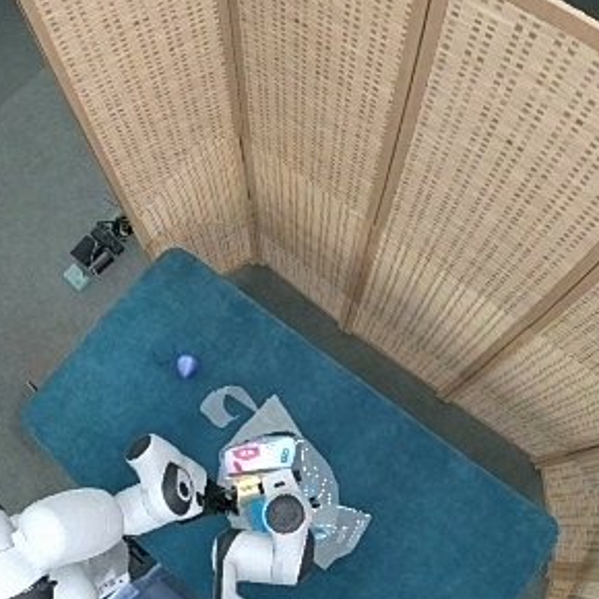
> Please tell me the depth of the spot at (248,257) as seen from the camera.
7.4ft.
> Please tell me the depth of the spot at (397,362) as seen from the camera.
6.9ft.
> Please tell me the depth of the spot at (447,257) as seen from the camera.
4.2ft.
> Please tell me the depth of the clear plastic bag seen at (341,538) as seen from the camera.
3.7ft.
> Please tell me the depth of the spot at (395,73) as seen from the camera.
3.0ft.
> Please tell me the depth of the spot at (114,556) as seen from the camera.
3.7ft.
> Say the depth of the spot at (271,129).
4.6ft.
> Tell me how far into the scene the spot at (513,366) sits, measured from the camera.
5.0ft.
